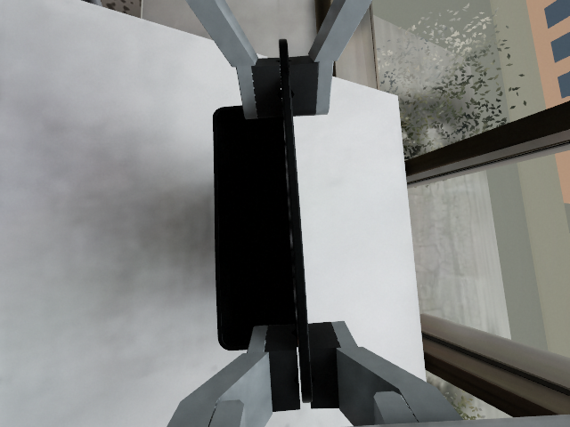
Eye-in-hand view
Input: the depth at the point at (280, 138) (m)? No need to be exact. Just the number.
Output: 0.16
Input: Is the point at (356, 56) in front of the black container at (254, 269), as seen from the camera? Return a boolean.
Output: false
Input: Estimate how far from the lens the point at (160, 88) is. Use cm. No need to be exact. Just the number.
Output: 19
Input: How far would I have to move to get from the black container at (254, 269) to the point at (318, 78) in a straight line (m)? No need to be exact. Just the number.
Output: 0.14
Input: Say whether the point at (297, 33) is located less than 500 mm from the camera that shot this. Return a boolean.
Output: false
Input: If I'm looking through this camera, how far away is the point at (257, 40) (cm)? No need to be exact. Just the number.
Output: 112
